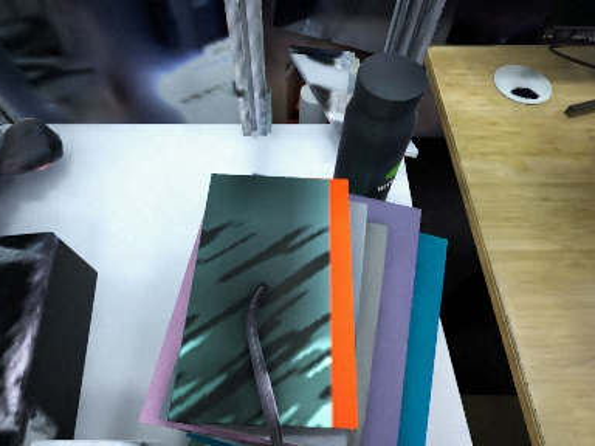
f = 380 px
I want to know how far the stacked book near (261, 216) is from the camera. A rough figure will do.
Answer: Approx. 0.37 m
How far is it from the dark curved rod near (256, 352) over to the stacked book near (261, 216)? A rough figure will do.
Answer: Approx. 0.13 m
Give me the range from the camera to the black bottle near (381, 143). A rough figure will do.
Answer: Approx. 0.40 m
Estimate how far the spot at pixel (431, 404) lies from the black bottle near (381, 143) in the physical scene. A rough figure will do.
Answer: Approx. 0.30 m
Work out how far the dark curved rod near (256, 352) is from the camera's viewpoint. A rough figure will do.
Answer: Approx. 0.30 m
between the spot at pixel (470, 335) and the spot at pixel (447, 154) which is further from camera
Answer: The spot at pixel (447, 154)
Which is nearer to us in this shot, the spot at pixel (371, 164) or the spot at pixel (217, 347)?
Answer: The spot at pixel (217, 347)
